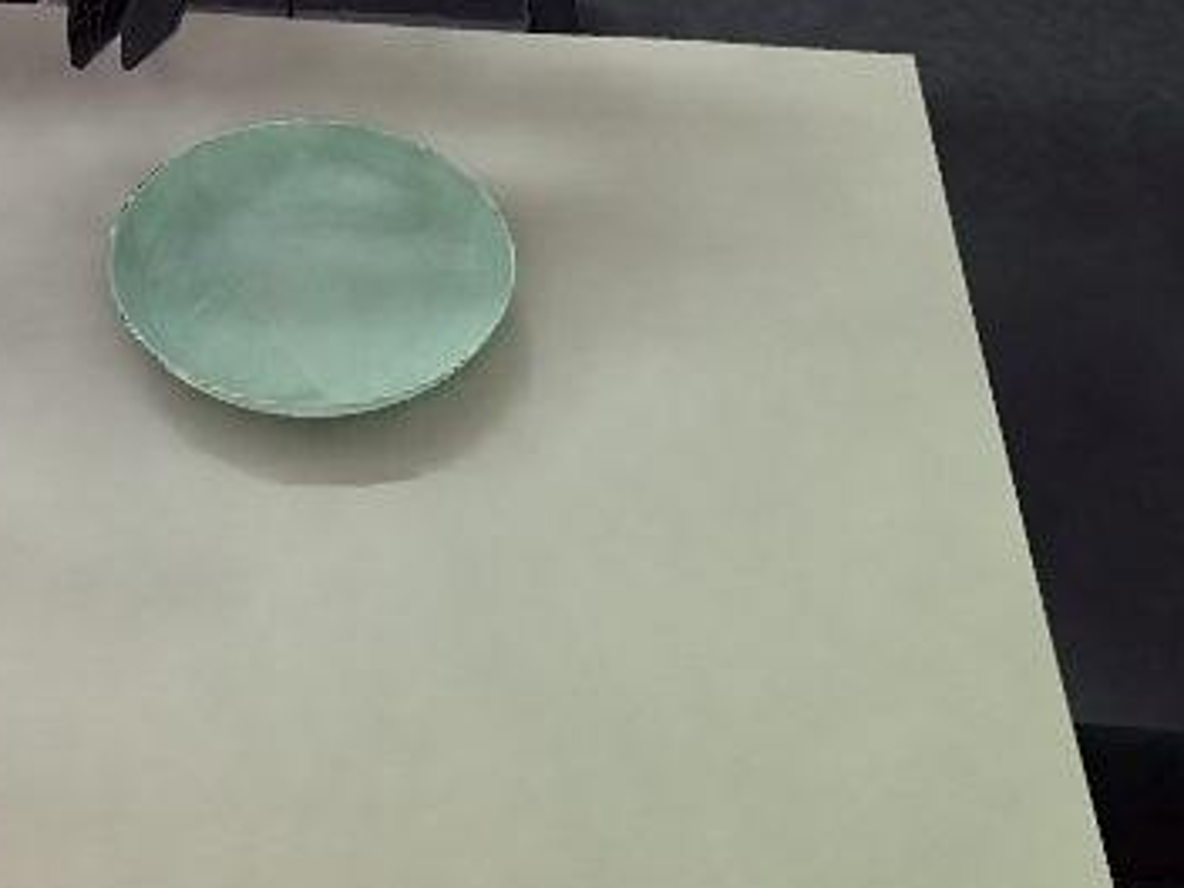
What's the depth of the green plate at pixel (x=361, y=243) in this frame in inches? Digits only.
38.4
Could a parallel gripper set to 5 in close around the green plate at pixel (x=361, y=243)?
no
